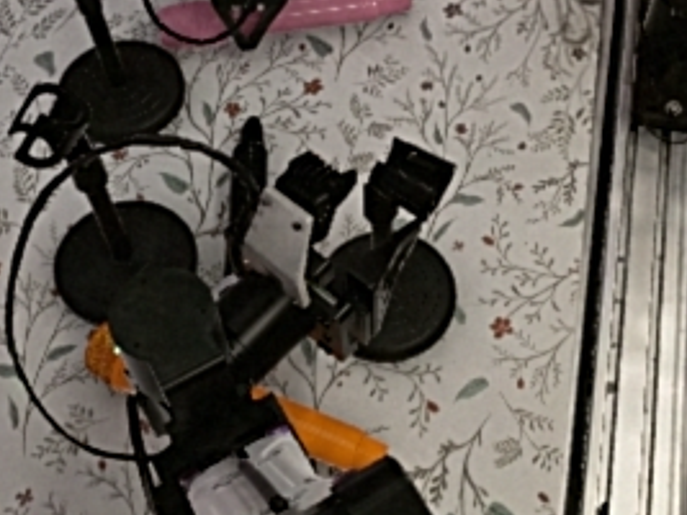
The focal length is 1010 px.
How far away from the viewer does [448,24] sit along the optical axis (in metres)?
0.963

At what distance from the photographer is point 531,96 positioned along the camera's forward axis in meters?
0.915

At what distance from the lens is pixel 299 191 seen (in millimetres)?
587

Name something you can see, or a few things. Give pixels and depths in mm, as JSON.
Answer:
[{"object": "tall black microphone stand", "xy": [124, 109], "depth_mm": 900}, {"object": "bright pink microphone", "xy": [387, 1], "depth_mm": 948}]

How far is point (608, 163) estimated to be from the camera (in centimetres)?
89.8

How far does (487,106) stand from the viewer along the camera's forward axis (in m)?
0.911

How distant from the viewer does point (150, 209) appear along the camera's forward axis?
33.44 inches
